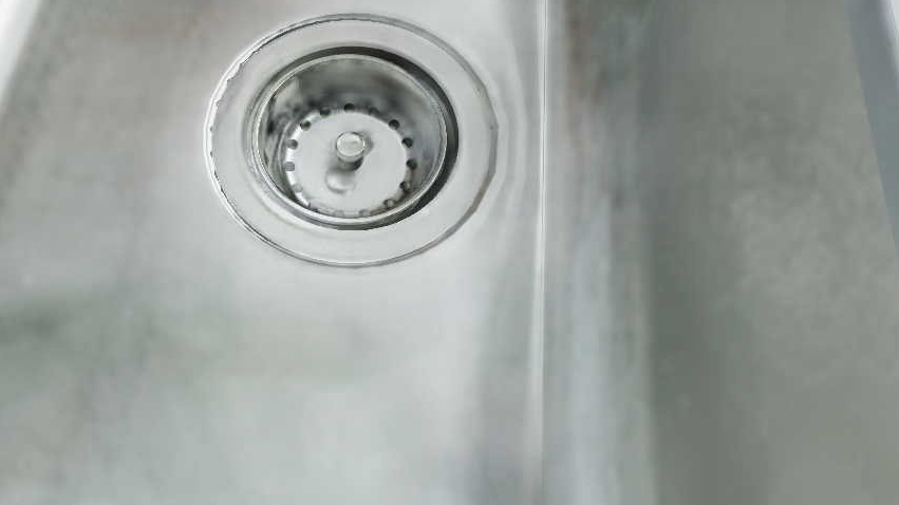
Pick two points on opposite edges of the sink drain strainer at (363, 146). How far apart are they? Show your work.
True size ~ 7.9 cm
Edges: (264, 97), (434, 182)
Size in the image = sqrt((434 - 264)**2 + (182 - 97)**2) = 190 px
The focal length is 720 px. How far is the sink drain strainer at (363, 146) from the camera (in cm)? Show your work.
Distance = focal length * true size / size in the image = 720 * 7.9 / 190 = 29.9 cm
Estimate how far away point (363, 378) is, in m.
0.248
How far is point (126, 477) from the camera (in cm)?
23.0
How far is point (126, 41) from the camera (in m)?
0.303
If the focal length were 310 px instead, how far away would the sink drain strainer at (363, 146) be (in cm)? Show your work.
Distance = focal length * true size / size in the image = 310 * 7.9 / 190 = 12.9 cm
